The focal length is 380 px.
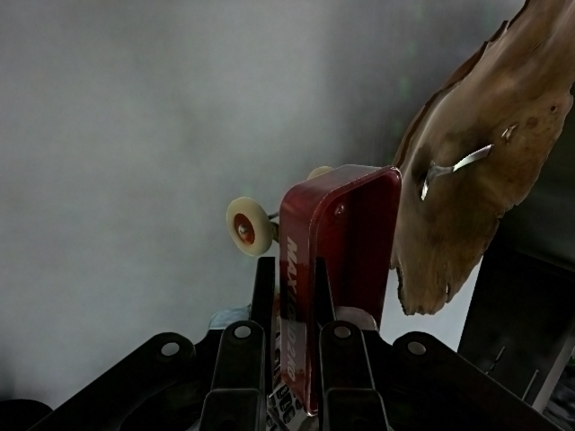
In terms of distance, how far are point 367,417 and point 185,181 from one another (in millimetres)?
128

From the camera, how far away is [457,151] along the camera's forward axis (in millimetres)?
358

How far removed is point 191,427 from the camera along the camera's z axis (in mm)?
102

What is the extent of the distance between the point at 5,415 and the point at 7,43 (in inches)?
5.18

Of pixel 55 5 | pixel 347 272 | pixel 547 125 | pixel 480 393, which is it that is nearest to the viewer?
pixel 480 393

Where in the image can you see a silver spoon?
(423, 175)

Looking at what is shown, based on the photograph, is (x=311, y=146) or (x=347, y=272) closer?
(x=347, y=272)

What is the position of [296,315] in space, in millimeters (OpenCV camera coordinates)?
(3, 35, 130)

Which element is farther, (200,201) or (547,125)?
(547,125)

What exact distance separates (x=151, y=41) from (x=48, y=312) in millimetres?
112

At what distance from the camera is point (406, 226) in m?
0.29

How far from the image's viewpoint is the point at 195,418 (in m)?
0.10

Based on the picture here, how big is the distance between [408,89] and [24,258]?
25.4 centimetres

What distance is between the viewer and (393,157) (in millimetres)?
295

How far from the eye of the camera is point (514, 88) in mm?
345

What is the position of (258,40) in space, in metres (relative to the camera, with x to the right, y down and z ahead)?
(-0.013, -0.080, 0.172)

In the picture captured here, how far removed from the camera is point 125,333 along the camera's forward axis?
0.581 ft

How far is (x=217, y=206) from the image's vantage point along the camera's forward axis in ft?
0.62
